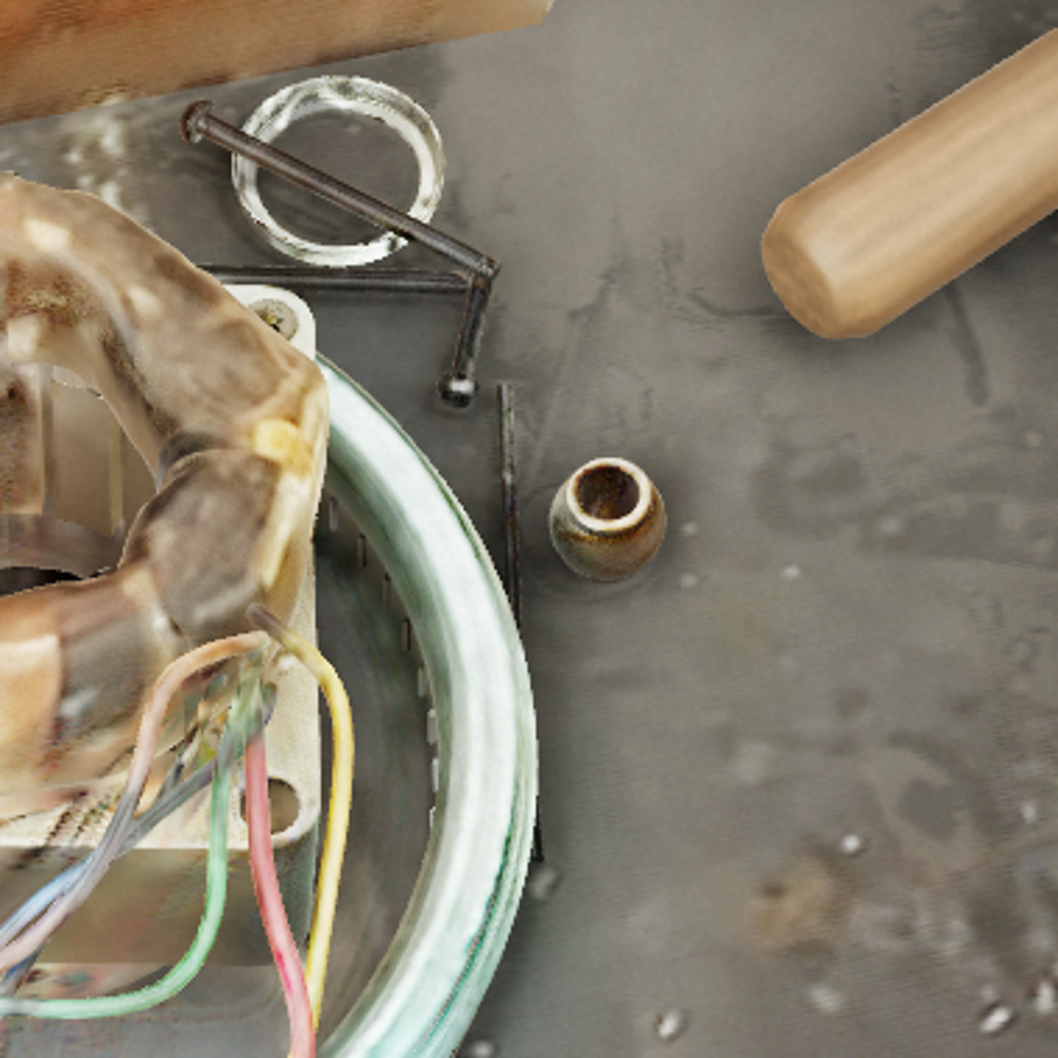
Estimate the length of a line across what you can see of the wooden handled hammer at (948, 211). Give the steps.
Actual size: about 2.1 cm
Edges: (896, 129), (979, 259)
Apparent size = sqrt((979 - 896)^2 + (259 - 129)^2) = 154 px
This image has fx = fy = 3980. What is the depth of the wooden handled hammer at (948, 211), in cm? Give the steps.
Depth = focal length * actual size / apparent size = 3980 * 2.1 / 154 = 54.3 cm
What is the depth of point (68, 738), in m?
0.448
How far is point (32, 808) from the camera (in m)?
0.463
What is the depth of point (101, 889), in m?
0.471
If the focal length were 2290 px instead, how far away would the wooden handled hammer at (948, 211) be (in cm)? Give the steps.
Depth = focal length * actual size / apparent size = 2290 * 2.1 / 154 = 31.2 cm
